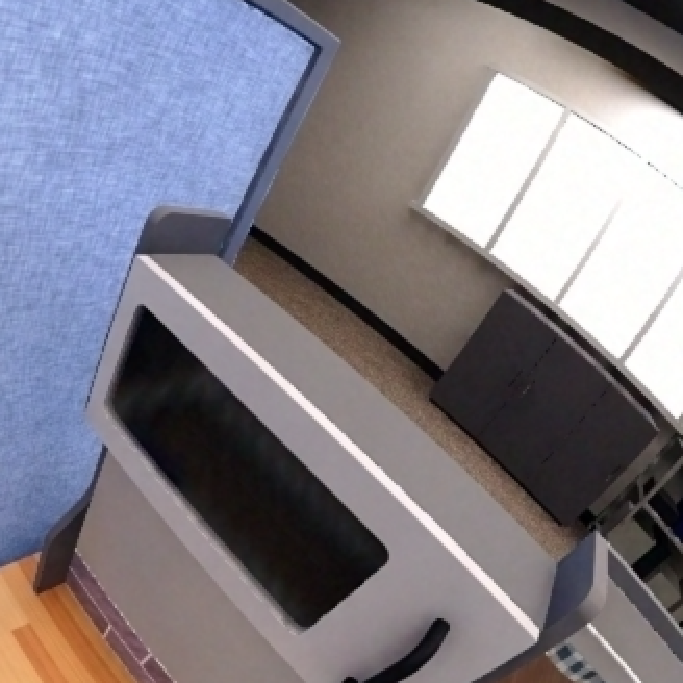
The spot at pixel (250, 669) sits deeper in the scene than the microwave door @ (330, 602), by 93 mm.
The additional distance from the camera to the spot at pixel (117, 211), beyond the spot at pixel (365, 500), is 133 mm.
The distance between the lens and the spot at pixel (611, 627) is 233 mm.
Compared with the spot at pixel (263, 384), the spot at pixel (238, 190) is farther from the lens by 218 mm.
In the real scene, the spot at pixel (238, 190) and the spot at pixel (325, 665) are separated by 427 mm, point to point.
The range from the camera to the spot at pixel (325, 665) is 246 mm.
